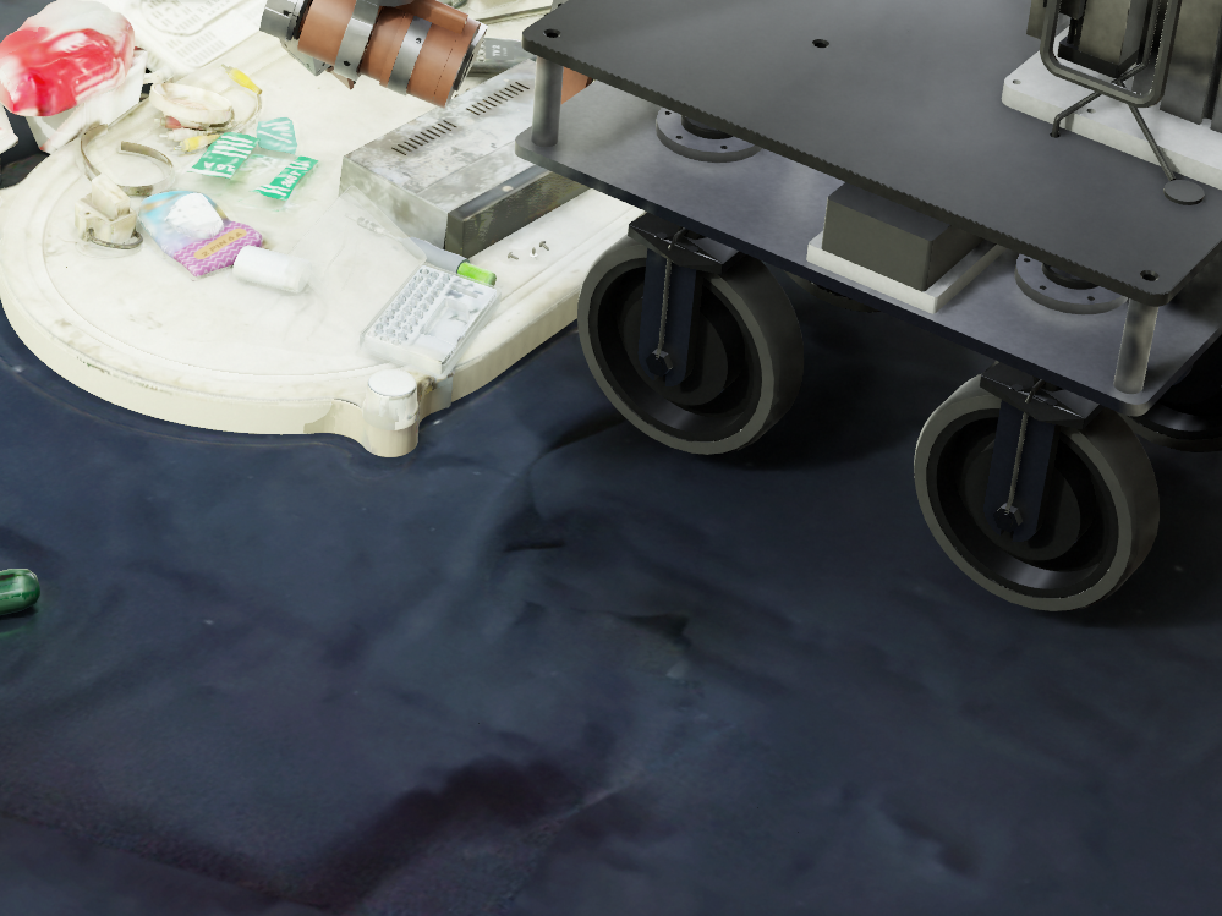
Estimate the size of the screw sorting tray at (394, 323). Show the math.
True size ≈ 16.2 cm
Opposite edges: (307, 232), (468, 346)
Size in pixels = sqrt((468 - 307)^2 + (346 - 232)^2) = 197 px
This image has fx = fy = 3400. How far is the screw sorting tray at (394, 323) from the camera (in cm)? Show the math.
Depth = focal length * true size / size in pixels = 3400 * 16.2 / 197 = 279.6 cm
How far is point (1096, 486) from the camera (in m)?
2.488
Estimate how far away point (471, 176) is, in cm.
287.8
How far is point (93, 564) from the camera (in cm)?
252.4
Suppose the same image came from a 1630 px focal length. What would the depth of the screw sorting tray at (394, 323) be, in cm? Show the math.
Depth = focal length * true size / size in pixels = 1630 * 16.2 / 197 = 134.0 cm
